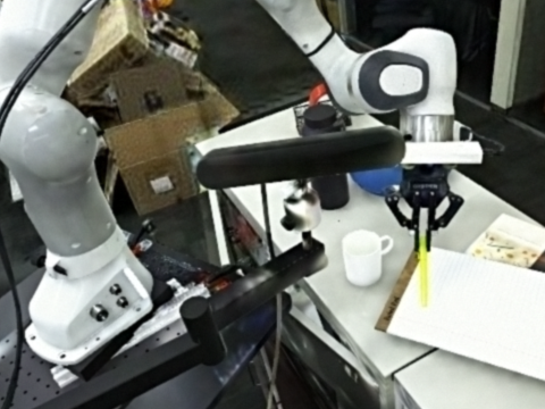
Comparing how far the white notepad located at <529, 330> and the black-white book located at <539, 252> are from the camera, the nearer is the white notepad.
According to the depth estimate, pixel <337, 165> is 42.3 centimetres from the camera.
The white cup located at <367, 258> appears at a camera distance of 92.1 centimetres.
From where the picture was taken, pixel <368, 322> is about 89.9 centimetres away.
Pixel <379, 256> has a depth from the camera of 94.1 centimetres.
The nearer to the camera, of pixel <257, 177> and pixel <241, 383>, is pixel <257, 177>.
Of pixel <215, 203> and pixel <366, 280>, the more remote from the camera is pixel <215, 203>.
